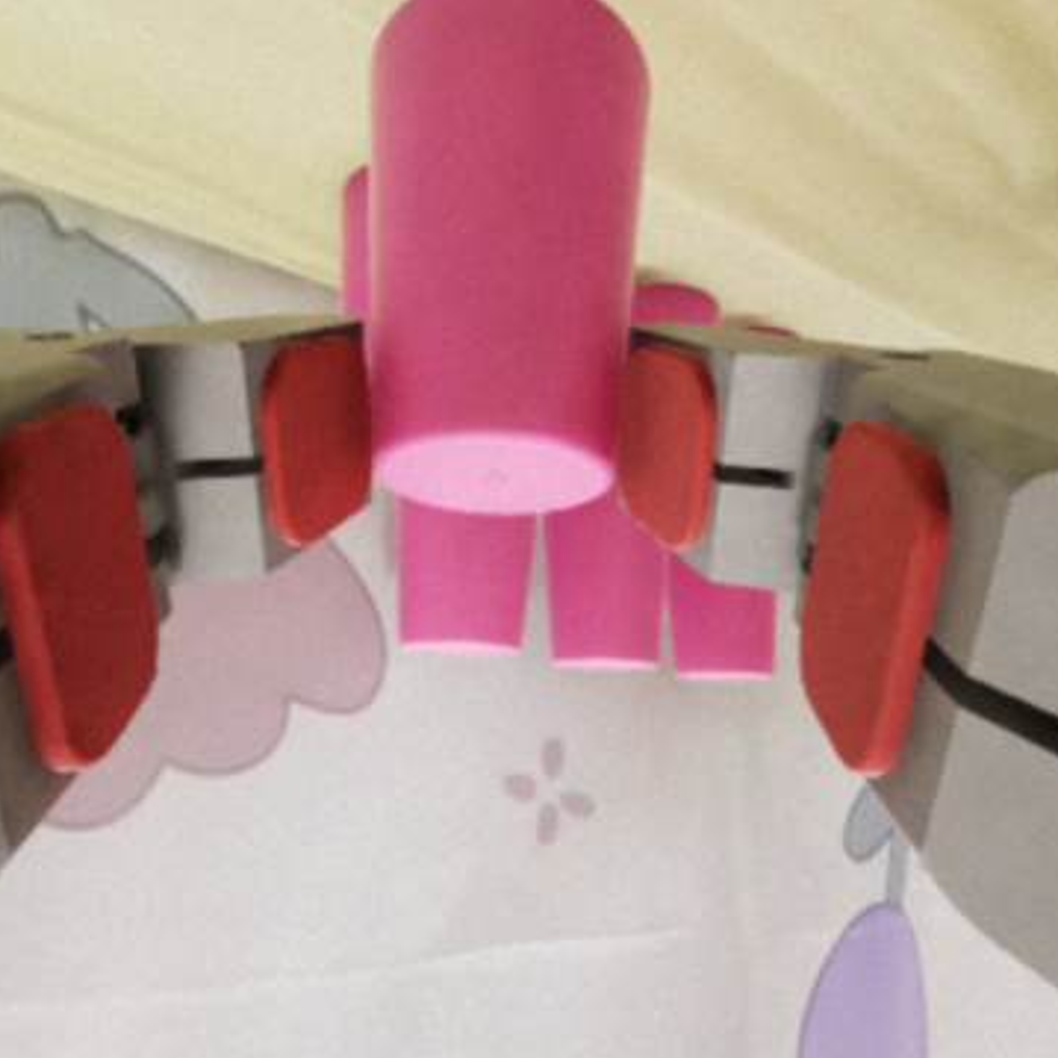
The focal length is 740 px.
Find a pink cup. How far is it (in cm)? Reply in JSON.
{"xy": [531, 60], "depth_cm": 12.7}
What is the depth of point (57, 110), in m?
0.253
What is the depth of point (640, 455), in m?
0.127
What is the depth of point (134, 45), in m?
0.228
